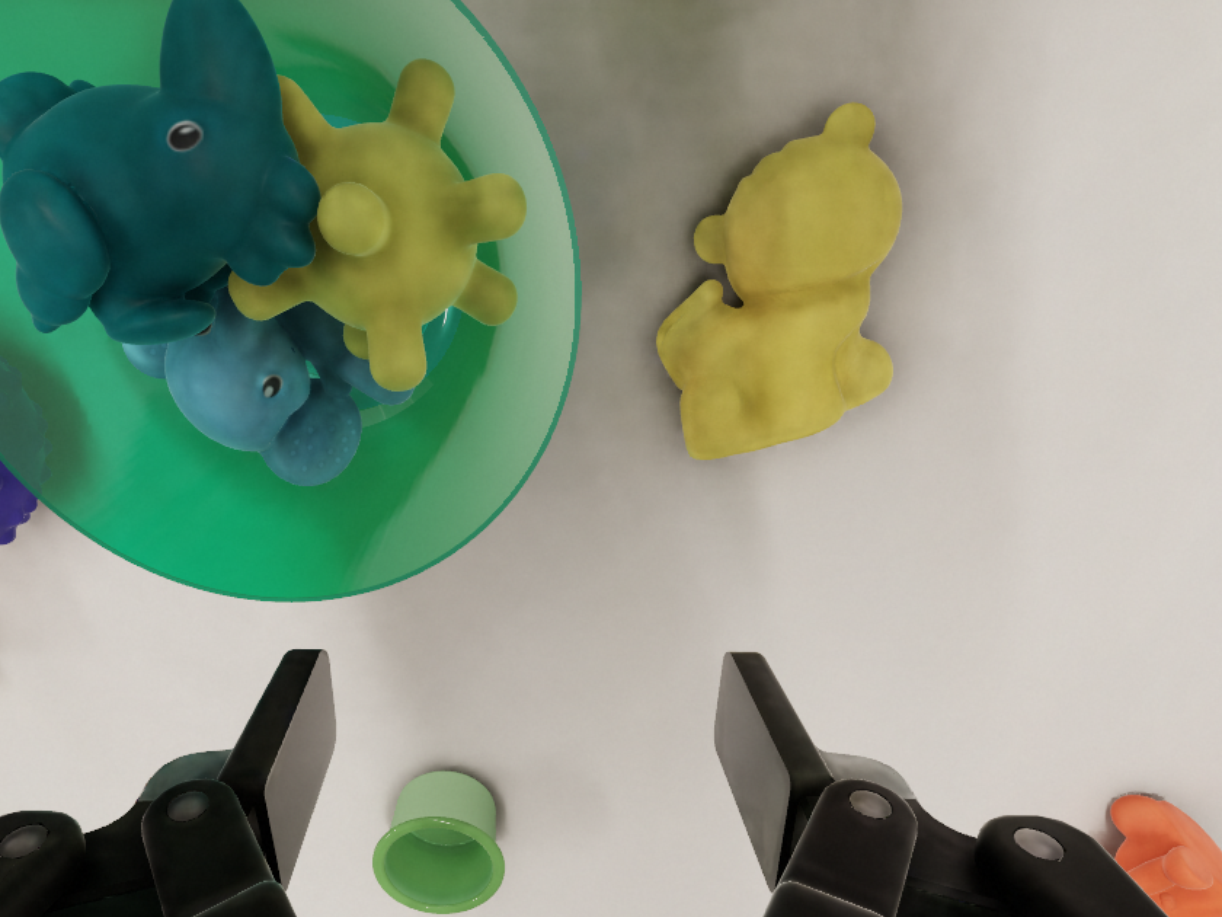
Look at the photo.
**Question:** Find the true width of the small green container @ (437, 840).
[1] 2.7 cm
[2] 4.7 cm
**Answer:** [2]

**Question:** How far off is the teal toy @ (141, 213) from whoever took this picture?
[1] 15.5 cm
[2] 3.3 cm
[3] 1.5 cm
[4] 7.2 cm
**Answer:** [1]

